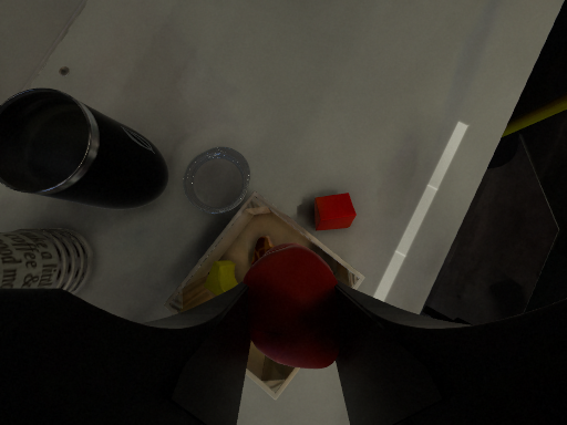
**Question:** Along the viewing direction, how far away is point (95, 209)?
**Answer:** 25.5 cm

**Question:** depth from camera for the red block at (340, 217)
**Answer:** 21.2 cm

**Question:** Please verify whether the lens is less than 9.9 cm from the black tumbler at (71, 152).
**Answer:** no

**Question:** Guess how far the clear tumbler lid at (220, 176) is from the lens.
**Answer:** 24.9 cm

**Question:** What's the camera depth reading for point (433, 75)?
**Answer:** 26.6 cm

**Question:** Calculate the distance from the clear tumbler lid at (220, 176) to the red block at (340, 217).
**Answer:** 15.4 cm

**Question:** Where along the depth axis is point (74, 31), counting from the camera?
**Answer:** 27.6 cm

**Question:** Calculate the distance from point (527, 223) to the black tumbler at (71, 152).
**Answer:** 182.2 cm

